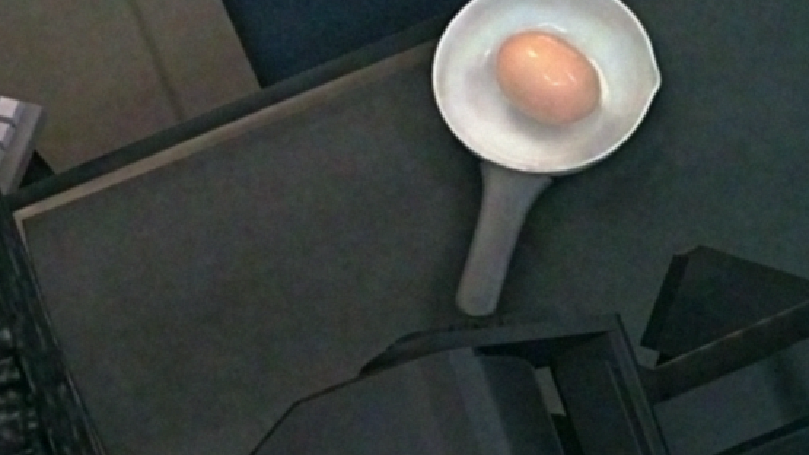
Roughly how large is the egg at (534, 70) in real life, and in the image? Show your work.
True span ≈ 6.0 cm
Edge pixels: (497, 52), (598, 103)
Span in the image = √((598 − 497)² + (103 − 52)²) = 113 px
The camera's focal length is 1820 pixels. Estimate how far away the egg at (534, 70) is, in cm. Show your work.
Depth = focal length × true span ÷ span in the image = 1820 × 6.0 ÷ 113 = 96.6 cm
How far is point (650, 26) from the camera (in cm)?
100.0
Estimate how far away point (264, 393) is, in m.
0.961
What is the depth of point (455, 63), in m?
0.996
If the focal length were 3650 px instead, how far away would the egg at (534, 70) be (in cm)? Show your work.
Depth = focal length × true span ÷ span in the image = 3650 × 6.0 ÷ 113 = 193.8 cm
